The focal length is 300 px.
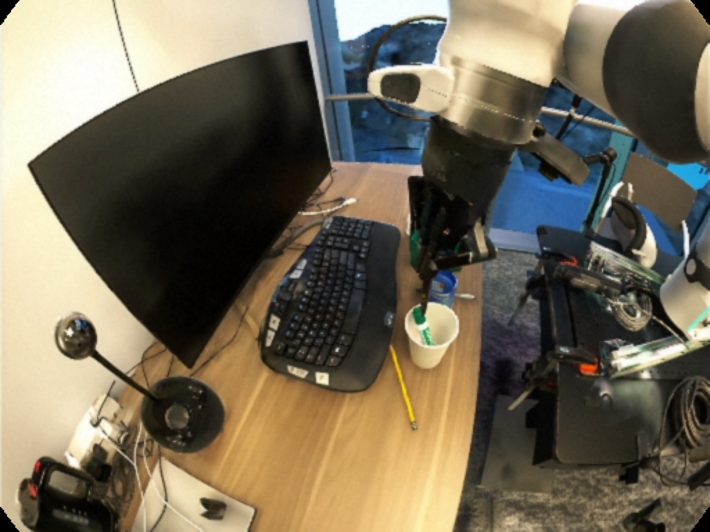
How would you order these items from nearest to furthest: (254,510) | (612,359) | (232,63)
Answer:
(254,510)
(612,359)
(232,63)

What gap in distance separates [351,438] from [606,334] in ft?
1.730

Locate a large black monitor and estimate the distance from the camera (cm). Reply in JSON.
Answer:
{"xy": [254, 139], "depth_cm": 53.6}

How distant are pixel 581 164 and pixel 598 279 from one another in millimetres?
448

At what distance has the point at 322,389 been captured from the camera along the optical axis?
506mm

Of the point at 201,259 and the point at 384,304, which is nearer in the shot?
the point at 201,259

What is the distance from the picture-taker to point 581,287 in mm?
497

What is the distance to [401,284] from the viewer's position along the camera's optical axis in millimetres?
665

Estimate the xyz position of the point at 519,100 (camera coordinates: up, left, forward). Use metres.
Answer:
(0.105, -0.104, 0.147)

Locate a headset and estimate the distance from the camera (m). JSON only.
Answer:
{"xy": [630, 223], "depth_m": 0.518}

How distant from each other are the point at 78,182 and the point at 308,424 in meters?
0.504

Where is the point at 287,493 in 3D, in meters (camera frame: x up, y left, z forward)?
(-0.370, 0.109, 0.370)

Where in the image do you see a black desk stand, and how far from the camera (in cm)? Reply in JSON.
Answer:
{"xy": [186, 430], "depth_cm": 37.4}

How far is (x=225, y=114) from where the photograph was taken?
444 mm

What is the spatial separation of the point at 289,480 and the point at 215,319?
31.8cm

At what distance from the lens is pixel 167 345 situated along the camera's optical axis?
39.8 centimetres

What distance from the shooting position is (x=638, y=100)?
0.080 metres

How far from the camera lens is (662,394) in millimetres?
311

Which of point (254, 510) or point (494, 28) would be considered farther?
point (254, 510)

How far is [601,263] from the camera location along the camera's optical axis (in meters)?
0.524

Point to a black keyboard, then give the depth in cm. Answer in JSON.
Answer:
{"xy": [332, 288], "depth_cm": 61.9}
